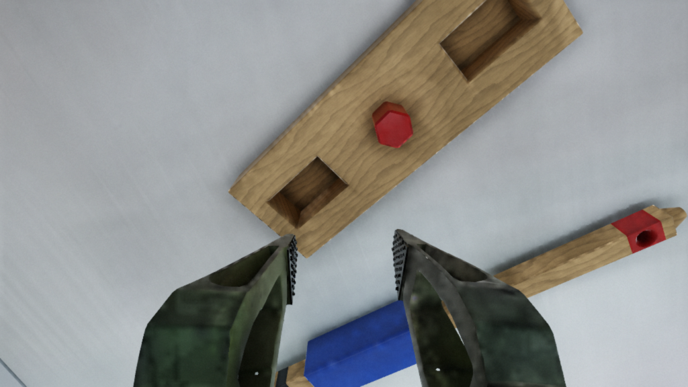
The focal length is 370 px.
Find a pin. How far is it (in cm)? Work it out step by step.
Position in the image: (392, 134)
Endpoints: (374, 128), (410, 120)
Span in the image = √((410 − 374)² + (128 − 120)²) = 37 px
Actual span ≈ 1.7 cm
Distance = focal length × actual span / span in the image = 370 × 1.7 / 37 = 17.0 cm
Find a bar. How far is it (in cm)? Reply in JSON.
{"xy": [658, 222], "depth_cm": 22.2}
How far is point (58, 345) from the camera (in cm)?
30.0
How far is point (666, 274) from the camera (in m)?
0.268
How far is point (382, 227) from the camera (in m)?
0.252
